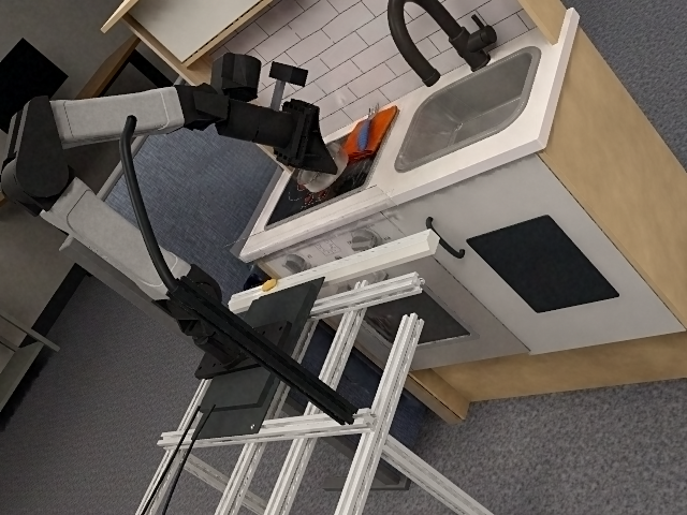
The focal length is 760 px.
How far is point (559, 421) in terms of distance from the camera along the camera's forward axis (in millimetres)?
1490

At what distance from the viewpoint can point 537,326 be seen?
1.29m

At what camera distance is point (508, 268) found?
1185 millimetres

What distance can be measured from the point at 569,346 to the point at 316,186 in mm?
512

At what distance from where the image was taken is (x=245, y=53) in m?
1.39

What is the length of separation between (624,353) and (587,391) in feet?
0.53

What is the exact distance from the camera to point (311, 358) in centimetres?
158.7

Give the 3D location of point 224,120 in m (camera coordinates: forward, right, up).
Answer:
(1.112, -0.174, 0.200)

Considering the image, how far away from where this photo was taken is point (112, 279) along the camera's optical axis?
1.33 metres

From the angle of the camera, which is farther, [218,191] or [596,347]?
[218,191]

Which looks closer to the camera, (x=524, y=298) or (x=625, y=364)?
(x=524, y=298)

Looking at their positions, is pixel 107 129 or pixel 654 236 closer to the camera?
pixel 107 129

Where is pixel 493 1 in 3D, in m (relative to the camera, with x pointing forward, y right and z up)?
(1.137, 0.224, 0.384)

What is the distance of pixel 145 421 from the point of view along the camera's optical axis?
287.4 cm

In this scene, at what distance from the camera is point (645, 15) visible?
7.181 feet

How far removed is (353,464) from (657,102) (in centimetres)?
145.5

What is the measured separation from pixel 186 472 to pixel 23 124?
1713 millimetres
